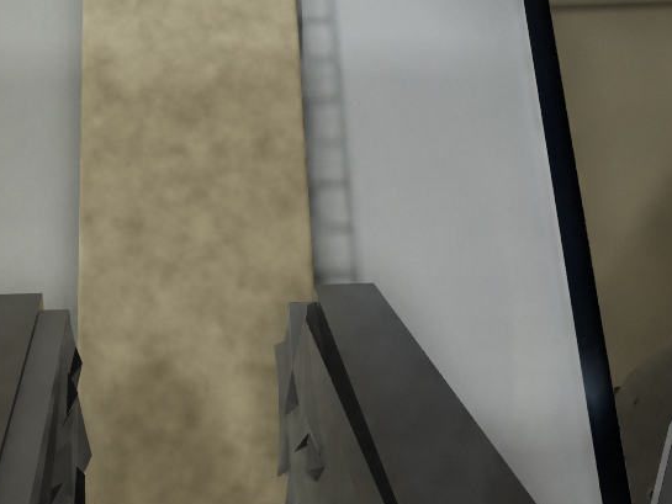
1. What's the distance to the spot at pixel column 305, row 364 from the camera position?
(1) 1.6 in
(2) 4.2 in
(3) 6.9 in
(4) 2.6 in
4
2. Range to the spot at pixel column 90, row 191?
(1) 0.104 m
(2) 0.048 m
1
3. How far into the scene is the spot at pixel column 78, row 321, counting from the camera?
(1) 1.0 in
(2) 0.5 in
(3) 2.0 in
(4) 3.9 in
4
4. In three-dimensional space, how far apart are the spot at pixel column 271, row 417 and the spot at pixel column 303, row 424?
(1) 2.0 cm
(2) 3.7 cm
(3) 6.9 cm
2
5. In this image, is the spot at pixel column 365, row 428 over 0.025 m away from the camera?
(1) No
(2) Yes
2
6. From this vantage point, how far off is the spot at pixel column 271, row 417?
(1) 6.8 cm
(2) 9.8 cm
2
